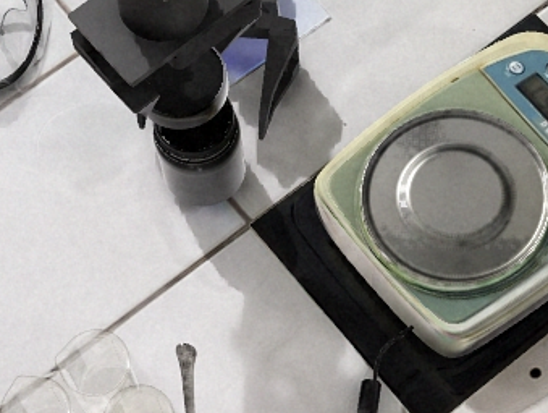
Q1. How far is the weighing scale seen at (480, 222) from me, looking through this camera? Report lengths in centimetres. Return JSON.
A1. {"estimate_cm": 116.2}

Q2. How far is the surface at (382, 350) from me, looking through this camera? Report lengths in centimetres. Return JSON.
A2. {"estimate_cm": 116.9}

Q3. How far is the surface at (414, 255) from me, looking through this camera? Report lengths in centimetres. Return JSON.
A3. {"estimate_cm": 115.9}

